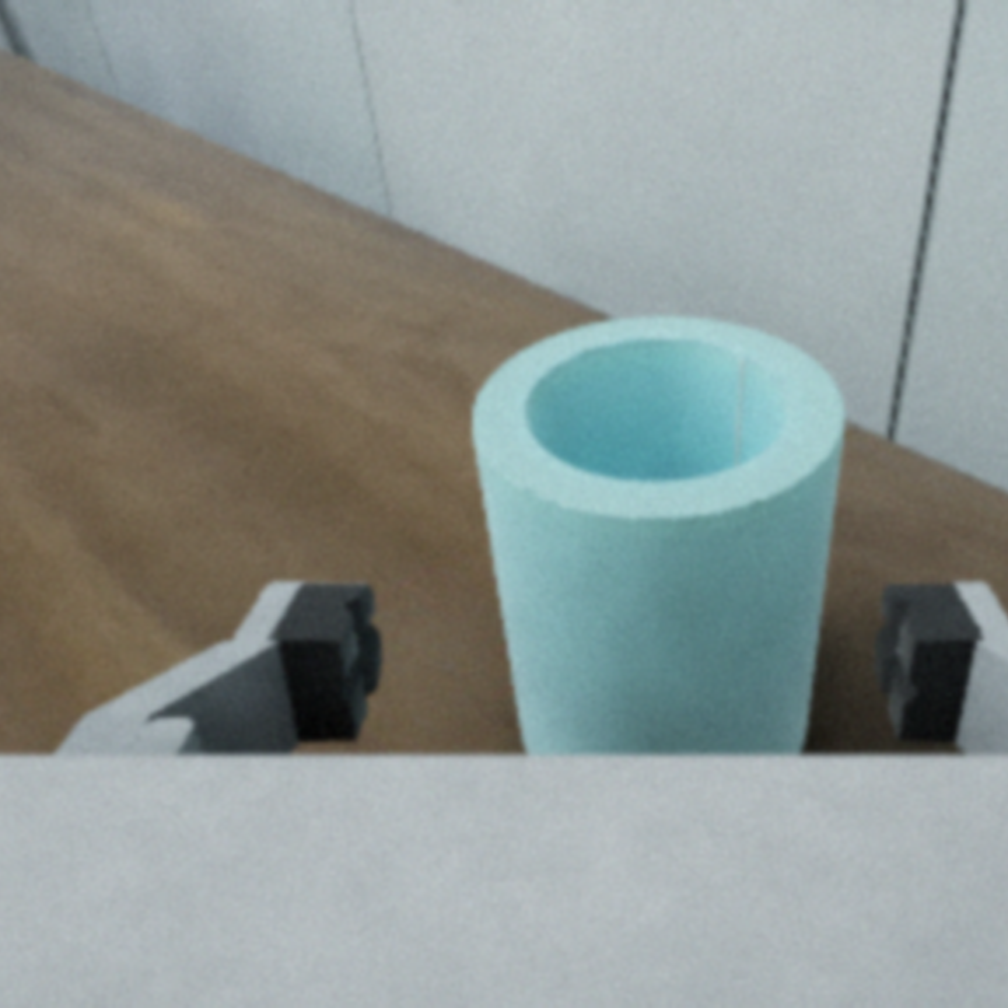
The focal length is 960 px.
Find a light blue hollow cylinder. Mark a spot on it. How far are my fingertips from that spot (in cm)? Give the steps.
Where the fingertips would meet: at (628, 615), depth ≈ 15.0 cm
Light blue hollow cylinder: at (691, 642), depth ≈ 15.6 cm
Forward = object depth - fingertip depth = 15.6 - 15.0 = 0.6 cm
Right of the fingertips ≈ 1.0 cm
Down from the fingertips ≈ 0.5 cm
Total distance = √(forward² + right² + down²) = √(0.6² + 1.0² + 0.5²) = 1.3 cm
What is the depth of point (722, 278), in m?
0.420
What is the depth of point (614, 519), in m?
0.141
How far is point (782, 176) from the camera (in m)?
0.370
